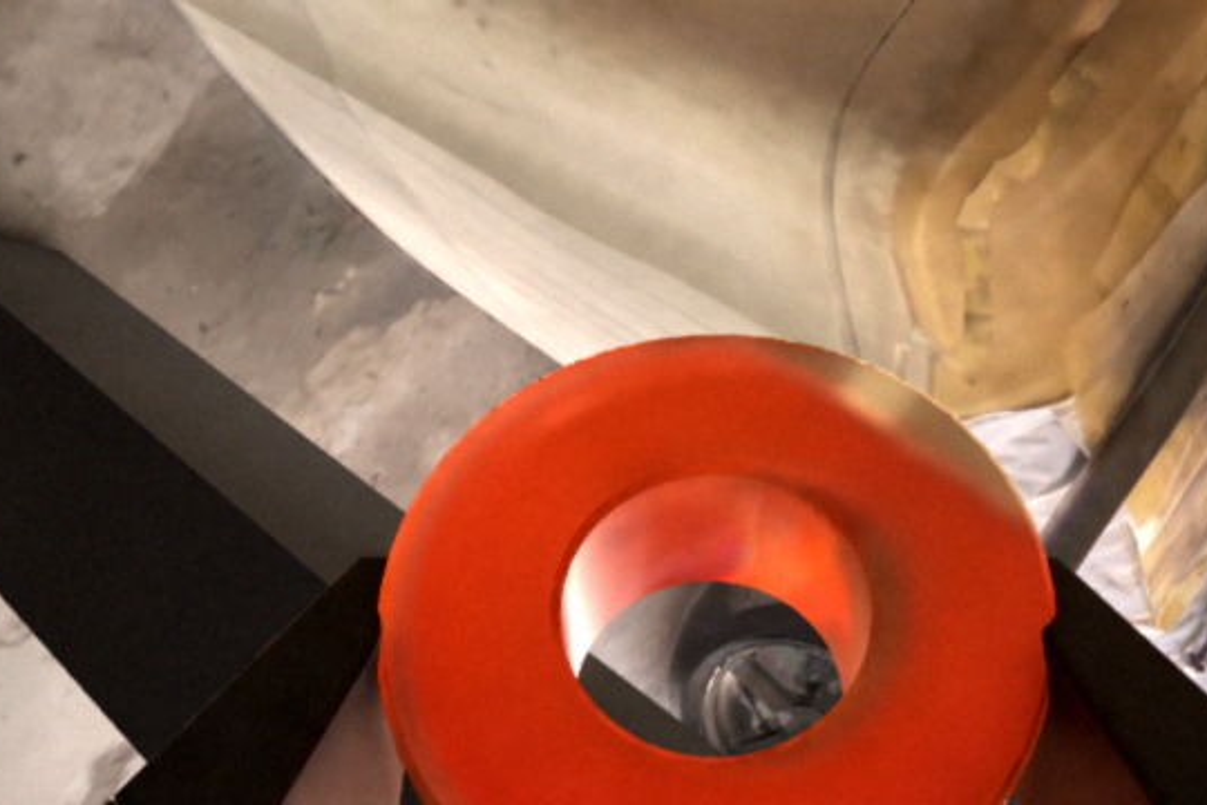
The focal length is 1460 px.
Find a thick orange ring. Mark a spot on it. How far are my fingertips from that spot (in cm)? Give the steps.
Where the fingertips would meet: pixel (681, 604), depth ≈ 12.6 cm
Thick orange ring: pixel (928, 513), depth ≈ 11.6 cm
Ahead = object depth - fingertip depth = 11.6 - 12.6 = -1.0 cm
Right of the fingertips ≈ 2.0 cm
Down from the fingertips ≈ -0.9 cm
Straight-line distance = √(ahead² + right² + down²) = √((-1.0)² + 2.0² + (-0.9)²) = 2.4 cm
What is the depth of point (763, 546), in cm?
12.8
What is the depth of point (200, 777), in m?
0.094
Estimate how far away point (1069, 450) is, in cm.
64.0
